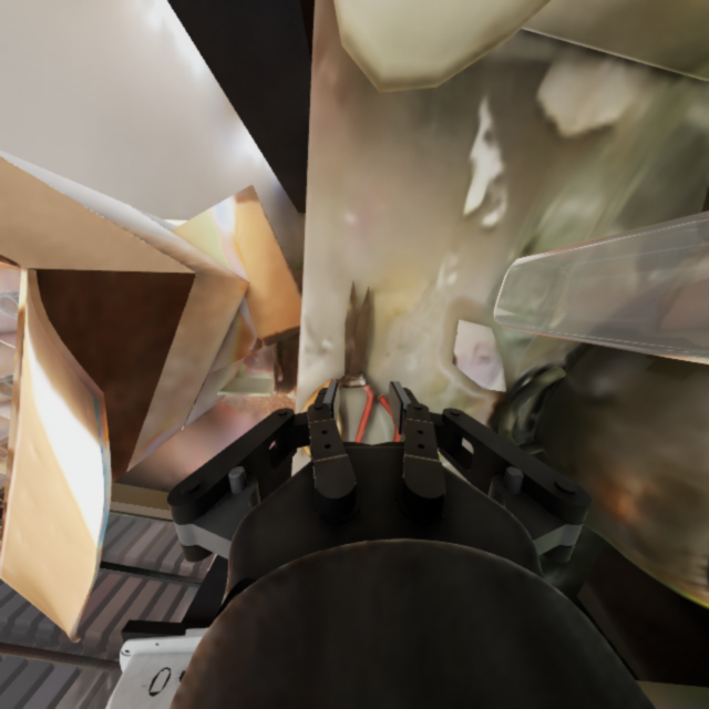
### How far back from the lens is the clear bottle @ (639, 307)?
9.7 cm

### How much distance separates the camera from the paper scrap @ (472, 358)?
21.4 cm

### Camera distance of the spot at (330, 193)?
18.0 cm

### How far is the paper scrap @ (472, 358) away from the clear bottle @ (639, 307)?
12.0 cm

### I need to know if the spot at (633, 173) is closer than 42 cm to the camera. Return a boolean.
true

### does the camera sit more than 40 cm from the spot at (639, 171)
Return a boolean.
false

